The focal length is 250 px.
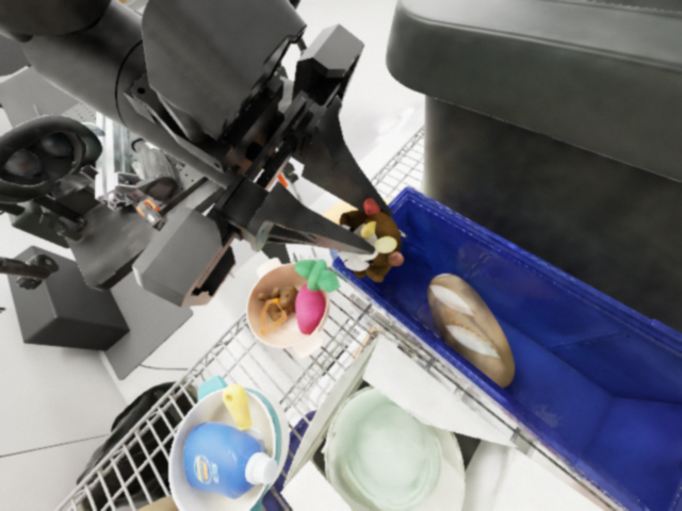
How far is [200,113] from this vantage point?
0.097 meters

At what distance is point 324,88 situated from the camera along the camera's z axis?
171mm

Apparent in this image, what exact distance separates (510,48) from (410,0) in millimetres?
90

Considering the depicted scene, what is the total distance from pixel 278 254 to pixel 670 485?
87.7 centimetres

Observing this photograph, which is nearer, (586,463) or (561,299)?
(586,463)

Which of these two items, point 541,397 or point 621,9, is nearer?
point 621,9

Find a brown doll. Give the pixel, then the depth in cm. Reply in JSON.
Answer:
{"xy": [373, 231], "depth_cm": 15.9}

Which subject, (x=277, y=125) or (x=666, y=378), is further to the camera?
(x=666, y=378)

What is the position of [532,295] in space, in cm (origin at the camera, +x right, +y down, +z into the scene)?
(20.3, 4.2, 26.4)

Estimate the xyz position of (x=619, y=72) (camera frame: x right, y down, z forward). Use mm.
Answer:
(133, -87, 119)

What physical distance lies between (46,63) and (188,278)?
0.128 meters

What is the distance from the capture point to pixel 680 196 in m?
0.159

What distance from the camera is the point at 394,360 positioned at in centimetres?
21.6

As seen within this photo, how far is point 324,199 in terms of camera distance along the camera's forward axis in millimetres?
1429

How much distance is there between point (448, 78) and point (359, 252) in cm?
13.4

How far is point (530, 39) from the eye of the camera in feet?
0.440

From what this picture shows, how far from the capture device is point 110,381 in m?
1.138

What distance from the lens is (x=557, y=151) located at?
0.190m

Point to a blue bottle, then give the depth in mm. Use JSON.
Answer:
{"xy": [211, 448], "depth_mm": 271}

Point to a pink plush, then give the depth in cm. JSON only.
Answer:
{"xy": [308, 294], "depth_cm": 34.2}
